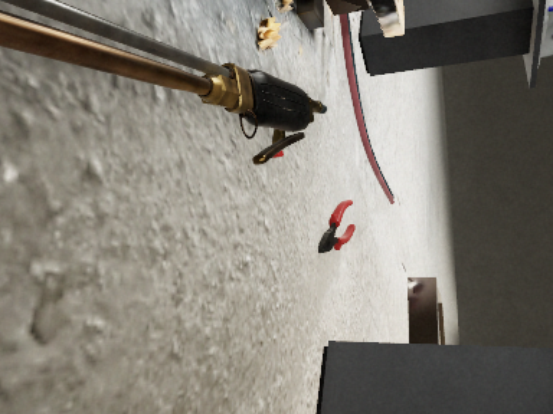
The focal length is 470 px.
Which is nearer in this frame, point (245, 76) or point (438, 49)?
point (245, 76)

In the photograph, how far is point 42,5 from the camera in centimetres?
22.0

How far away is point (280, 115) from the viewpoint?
1.429ft

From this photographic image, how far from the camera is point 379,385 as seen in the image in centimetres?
60.2

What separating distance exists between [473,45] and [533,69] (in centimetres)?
13.7

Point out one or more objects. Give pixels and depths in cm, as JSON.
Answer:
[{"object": "blowtorch", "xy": [284, 112], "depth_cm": 44.3}, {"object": "small golden scrap", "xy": [268, 30], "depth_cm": 50.4}, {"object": "red handled pliers", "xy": [330, 243], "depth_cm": 67.8}]

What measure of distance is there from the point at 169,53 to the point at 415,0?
0.903 metres

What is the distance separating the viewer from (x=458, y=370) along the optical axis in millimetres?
578

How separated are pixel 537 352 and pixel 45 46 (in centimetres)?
59.9

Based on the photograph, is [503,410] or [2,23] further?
[503,410]

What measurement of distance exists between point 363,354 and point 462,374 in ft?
0.423

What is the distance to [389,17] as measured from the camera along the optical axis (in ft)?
2.201

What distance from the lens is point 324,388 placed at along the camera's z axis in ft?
2.048

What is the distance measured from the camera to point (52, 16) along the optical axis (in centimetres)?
22.8

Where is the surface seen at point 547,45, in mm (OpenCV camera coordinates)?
(578, -345, 964)

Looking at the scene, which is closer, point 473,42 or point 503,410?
point 503,410

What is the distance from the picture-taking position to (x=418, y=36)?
1.002 m

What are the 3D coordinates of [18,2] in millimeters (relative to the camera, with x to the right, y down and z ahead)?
(-112, -89, 211)
